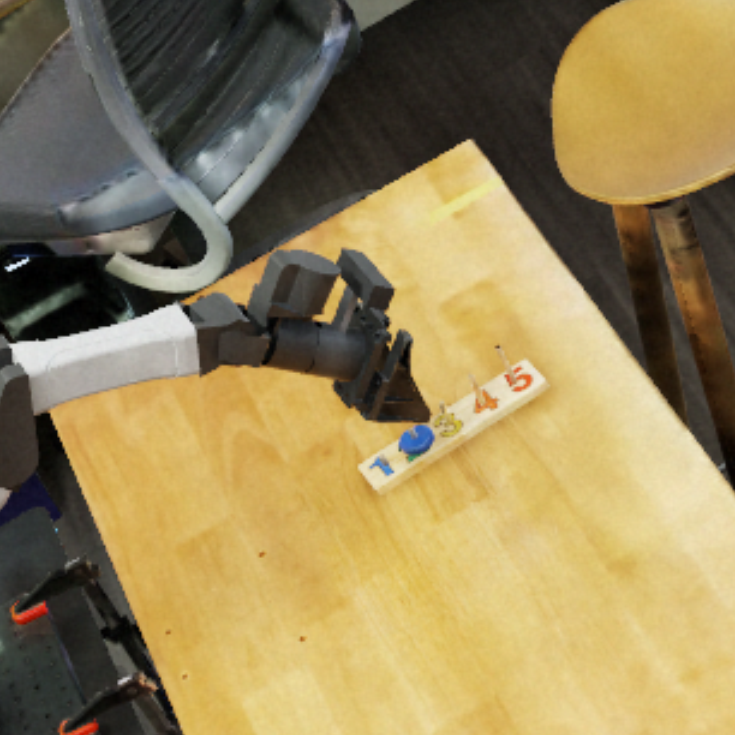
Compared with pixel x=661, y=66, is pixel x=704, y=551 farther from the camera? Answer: No.
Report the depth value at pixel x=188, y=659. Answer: 3.24 m.
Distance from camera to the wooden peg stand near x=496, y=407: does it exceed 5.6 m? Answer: No.
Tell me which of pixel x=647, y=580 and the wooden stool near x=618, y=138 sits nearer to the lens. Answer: Pixel x=647, y=580.
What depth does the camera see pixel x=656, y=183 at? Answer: 3.44 m.
